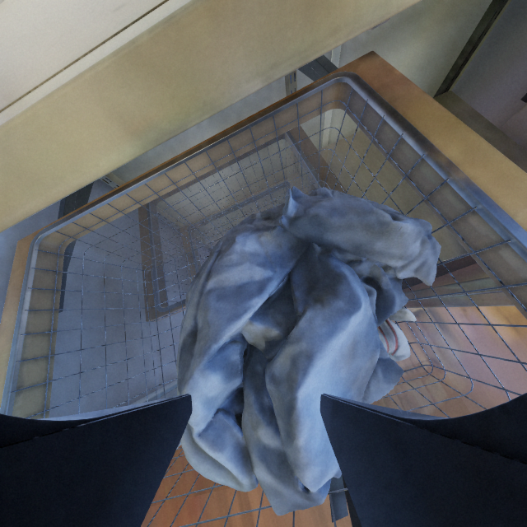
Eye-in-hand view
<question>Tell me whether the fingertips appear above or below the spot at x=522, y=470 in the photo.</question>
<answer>above</answer>
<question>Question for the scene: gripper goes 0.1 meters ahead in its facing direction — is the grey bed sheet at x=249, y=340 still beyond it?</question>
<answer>no</answer>
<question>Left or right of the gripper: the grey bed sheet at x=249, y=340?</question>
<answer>left</answer>
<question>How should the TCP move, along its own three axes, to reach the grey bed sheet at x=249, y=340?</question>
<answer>left: 0.011 meters, then down: 0.015 meters, then forward: 0.081 meters</answer>
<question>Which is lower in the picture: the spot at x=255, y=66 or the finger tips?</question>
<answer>the finger tips</answer>
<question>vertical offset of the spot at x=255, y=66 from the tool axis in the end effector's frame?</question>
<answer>up: 0.177 meters</answer>
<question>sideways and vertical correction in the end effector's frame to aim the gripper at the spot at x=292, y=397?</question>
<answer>right: 0.025 meters, then down: 0.019 meters</answer>
